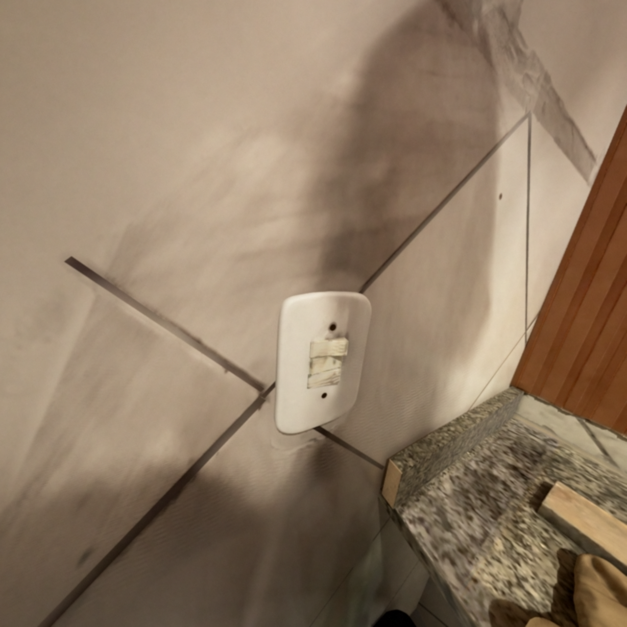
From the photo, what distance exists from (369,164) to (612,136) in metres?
0.56

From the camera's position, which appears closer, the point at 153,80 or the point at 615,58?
the point at 153,80

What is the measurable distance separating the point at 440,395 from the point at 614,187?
478 mm

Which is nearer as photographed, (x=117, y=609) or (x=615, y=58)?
(x=117, y=609)

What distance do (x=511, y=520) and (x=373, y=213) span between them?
44.6cm

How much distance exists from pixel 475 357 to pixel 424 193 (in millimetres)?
295

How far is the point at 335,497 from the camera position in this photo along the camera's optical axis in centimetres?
24.2

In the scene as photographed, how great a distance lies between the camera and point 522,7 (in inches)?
6.44

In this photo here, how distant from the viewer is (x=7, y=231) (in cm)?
7.5

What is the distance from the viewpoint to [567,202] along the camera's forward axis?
1.063 ft

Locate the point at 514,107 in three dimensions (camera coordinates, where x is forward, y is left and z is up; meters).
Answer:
(0.194, -0.201, 0.207)

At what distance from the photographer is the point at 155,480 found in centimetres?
13.0

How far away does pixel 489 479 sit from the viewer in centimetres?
31.9

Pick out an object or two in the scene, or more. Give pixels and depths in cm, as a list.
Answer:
- granite slab (415, 465): 26.2 cm
- white wall socket (340, 310): 15.3 cm

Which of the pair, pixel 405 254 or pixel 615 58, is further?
pixel 615 58

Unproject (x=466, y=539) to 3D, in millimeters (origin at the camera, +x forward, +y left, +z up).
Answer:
(246, -194, -288)

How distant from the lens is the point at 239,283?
120 millimetres

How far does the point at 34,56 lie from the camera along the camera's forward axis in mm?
68
